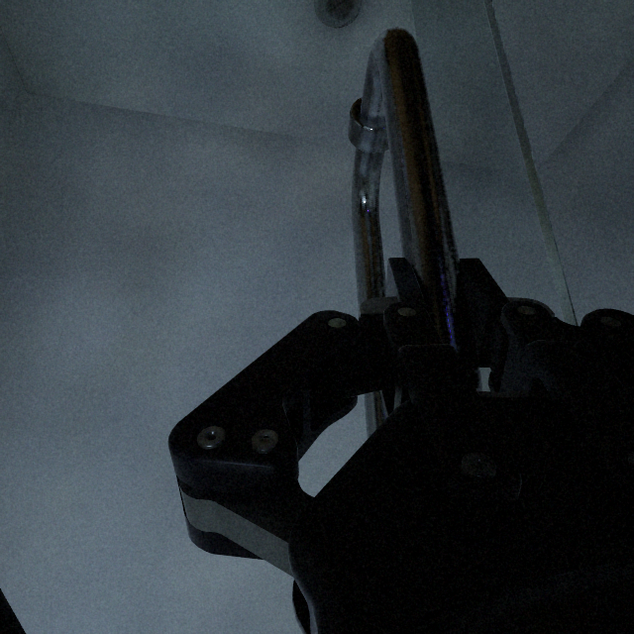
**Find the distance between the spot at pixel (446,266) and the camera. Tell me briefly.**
Approximately 152 millimetres.

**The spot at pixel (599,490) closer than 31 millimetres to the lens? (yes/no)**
No.

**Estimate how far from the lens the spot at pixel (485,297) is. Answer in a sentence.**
It's 137 millimetres away.

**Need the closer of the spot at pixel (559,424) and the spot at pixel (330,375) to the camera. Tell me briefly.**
Going with the spot at pixel (559,424).

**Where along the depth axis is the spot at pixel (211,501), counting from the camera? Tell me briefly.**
Roughly 84 millimetres.

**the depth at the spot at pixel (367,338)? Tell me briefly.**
Somewhere near 124 millimetres.

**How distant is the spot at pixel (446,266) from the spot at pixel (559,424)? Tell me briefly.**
approx 73 millimetres

